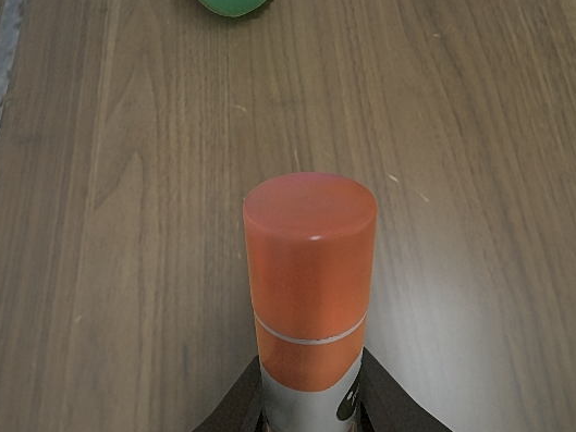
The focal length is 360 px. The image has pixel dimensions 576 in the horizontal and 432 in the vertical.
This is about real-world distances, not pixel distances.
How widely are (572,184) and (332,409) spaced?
16.1 cm

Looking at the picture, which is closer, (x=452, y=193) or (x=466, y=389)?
(x=466, y=389)

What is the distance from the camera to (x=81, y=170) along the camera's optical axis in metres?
0.213

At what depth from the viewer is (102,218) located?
200mm

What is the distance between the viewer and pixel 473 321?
0.155 meters

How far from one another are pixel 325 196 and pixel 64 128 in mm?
216

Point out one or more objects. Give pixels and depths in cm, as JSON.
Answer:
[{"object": "orange glue stick", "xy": [297, 396], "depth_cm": 8.3}, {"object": "orange cylinder", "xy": [309, 236], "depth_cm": 6.0}]

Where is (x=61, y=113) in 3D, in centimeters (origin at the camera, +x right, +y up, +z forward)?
(-14.1, 6.4, 22.9)

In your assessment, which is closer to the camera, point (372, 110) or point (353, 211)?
point (353, 211)

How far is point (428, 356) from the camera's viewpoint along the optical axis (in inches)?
6.05

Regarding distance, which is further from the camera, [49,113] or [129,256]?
[49,113]

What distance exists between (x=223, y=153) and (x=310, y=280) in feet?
0.493

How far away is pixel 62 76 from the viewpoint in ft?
0.783

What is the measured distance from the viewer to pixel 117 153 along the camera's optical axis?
0.697 ft

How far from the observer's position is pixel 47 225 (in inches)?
8.05

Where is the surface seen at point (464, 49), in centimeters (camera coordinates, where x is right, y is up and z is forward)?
(10.0, 9.4, 19.9)

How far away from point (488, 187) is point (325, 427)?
13.9cm

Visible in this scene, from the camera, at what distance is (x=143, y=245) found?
0.191m
